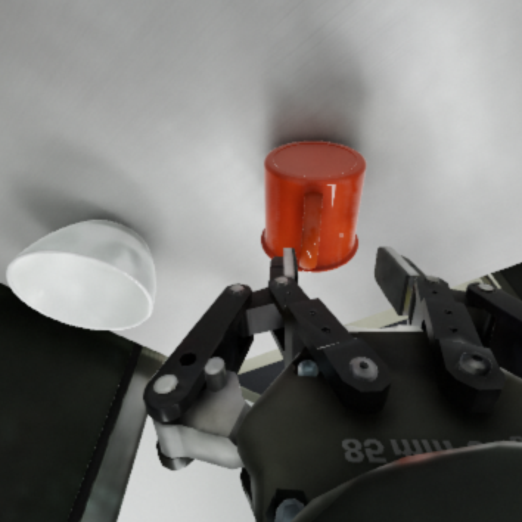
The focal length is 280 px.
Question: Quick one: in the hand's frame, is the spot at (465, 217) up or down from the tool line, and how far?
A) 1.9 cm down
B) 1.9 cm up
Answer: A

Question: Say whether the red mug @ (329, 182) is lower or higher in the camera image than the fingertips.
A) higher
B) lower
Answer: A

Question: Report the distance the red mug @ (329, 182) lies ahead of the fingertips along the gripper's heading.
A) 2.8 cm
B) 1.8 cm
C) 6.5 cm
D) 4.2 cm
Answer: D

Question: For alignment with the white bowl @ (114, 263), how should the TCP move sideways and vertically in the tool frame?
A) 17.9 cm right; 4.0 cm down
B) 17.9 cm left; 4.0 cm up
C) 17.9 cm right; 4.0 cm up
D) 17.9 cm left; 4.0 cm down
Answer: D

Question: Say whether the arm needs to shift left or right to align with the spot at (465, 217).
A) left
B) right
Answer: B

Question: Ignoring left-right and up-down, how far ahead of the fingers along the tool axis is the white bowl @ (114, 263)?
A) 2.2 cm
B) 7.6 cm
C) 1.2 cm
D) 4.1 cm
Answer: B

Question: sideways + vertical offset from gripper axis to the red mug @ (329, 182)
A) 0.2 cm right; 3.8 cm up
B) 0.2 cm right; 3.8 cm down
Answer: A

